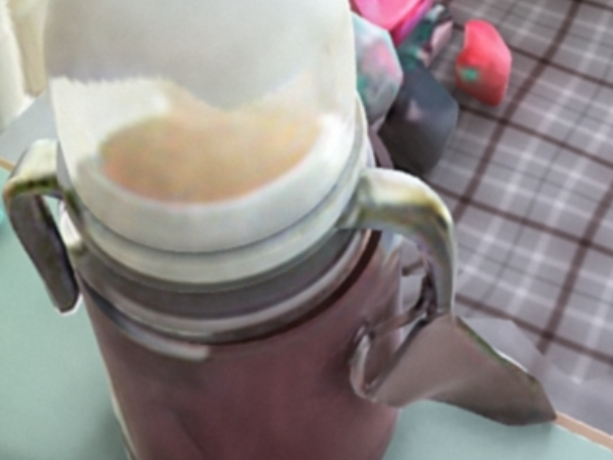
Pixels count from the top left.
Let me know the depth of the surface at (x=165, y=331). In centimeters, please.
26.0
How far does the camera sit from the bottle at pixel (x=308, y=355), in centimeters?
25.9
distance camera the dark grey pouch at pixel (x=417, y=135)
In centimeters, please.
64.9
Can you tell how far the surface at (x=598, y=435) is from the camera, in centimeters?
34.9
Distance of the surface at (x=77, y=39) from the lens, in centimeters?
21.4
Tell me by how much the surface at (x=402, y=445) is farther from the camera than the surface at (x=391, y=403). In centimeters, please.
7.3
Is it the surface at (x=302, y=64) or the surface at (x=416, y=224) that's farther from the camera?
surface at (x=416, y=224)
